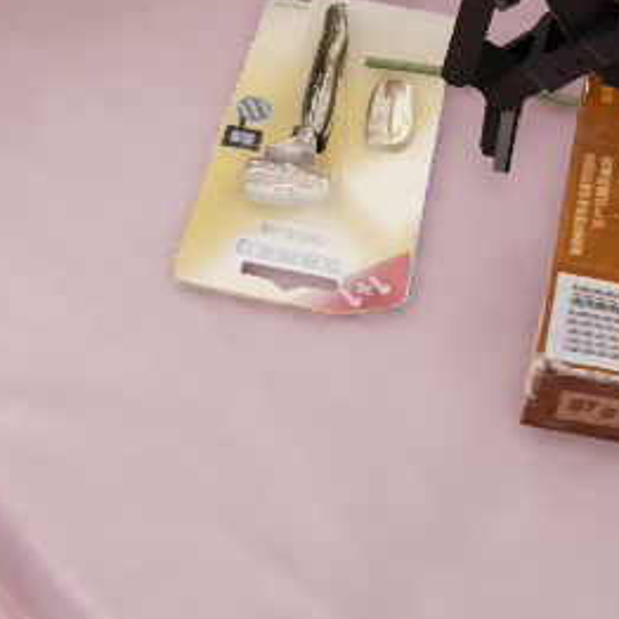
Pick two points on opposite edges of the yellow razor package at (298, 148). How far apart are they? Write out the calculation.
True size ≈ 9.8 cm
Edges: (217, 133), (432, 173)
Size in pixels = √((432 - 217)² + (173 - 133)²) = 219 px
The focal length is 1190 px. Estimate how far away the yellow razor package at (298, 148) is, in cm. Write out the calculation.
Distance from the camera = focal length · true size / size in pixels = 1190 · 9.8 / 219 = 53.3 cm
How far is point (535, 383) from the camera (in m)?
0.423
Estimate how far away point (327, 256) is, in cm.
49.4
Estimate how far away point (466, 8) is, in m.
0.419
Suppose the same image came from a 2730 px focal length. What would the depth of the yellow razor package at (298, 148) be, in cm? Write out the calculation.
Distance from the camera = focal length · true size / size in pixels = 2730 · 9.8 / 219 = 122.2 cm
